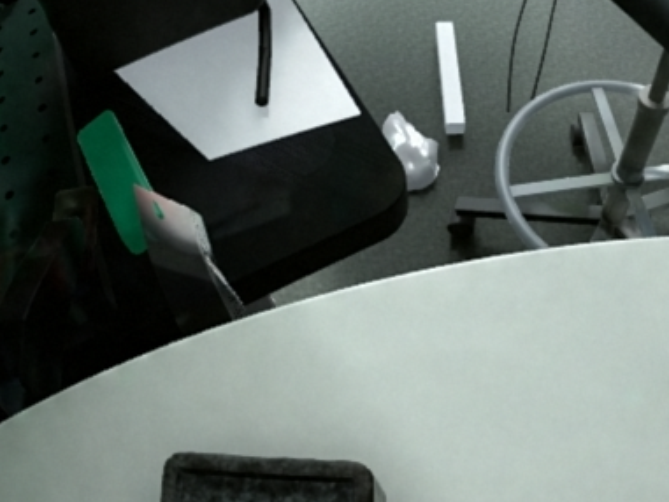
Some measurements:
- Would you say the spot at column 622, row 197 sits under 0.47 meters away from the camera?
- no
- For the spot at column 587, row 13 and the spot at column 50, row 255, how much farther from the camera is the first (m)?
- approx. 1.513 meters
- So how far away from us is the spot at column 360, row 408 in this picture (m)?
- approx. 0.175 meters
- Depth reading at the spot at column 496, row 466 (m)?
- approx. 0.161 meters
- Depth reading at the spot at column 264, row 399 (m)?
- approx. 0.180 meters
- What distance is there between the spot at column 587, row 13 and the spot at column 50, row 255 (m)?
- approx. 1.869 meters
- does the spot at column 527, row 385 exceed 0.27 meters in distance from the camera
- no
